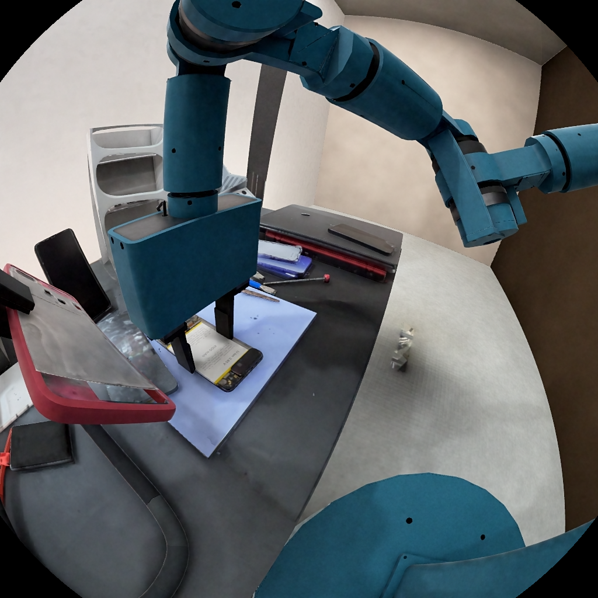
Prompt: The white battery at [220, 353] is how far from the camera? (Unit: m) Format: JSON
Response: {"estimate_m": 0.281}

Prompt: From where this photo was taken, how far away is the dark red slab at [307, 250]? (Unit: m) Format: JSON
Response: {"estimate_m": 0.535}

Prompt: How far does the white battery at [220, 353] sit from the dark red slab at [307, 250]? (Unit: m) Format: JSON
Response: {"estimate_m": 0.322}

Prompt: Tell me the depth offset from point [120, 410] to point [572, 346]. (Unit: m) Format: JSON
Response: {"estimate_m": 0.720}

Prompt: Point [356, 57] is how far from the camera? (Unit: m) Format: JSON
Response: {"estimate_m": 0.108}

